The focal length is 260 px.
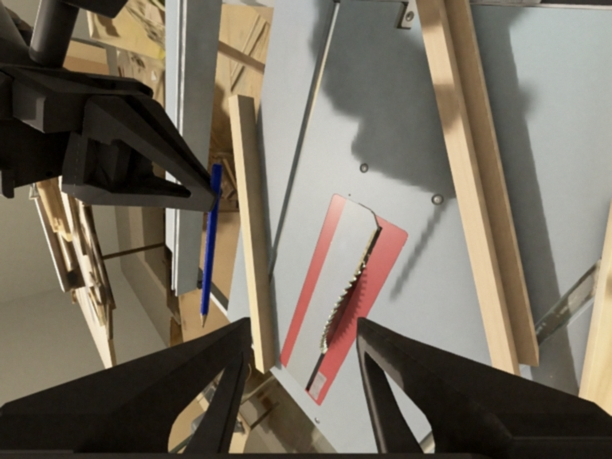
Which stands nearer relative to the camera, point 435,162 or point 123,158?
point 123,158

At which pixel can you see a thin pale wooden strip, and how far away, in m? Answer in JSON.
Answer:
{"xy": [475, 196], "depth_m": 0.176}

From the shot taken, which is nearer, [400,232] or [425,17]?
[425,17]

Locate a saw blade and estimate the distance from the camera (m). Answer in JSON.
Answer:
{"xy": [336, 315], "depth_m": 0.328}

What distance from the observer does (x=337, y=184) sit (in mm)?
306

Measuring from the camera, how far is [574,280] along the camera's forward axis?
0.612 ft

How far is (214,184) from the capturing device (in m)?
0.168

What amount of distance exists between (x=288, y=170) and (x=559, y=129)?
268mm

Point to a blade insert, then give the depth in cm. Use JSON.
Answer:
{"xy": [349, 241], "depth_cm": 31.1}

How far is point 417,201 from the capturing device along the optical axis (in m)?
0.249

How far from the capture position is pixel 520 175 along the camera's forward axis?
0.640ft

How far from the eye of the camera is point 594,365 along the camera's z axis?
0.171m

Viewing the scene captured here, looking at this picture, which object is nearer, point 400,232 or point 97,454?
point 97,454

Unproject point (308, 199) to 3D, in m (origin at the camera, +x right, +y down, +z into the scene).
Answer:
(0.004, -0.040, 0.341)

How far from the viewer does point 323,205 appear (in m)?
0.327

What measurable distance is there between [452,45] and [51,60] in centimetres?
25.5

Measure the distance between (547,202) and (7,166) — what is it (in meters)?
0.334

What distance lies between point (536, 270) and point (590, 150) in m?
0.090

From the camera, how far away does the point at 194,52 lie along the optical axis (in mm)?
373

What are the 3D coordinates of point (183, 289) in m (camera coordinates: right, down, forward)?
(-0.295, 0.145, 0.619)
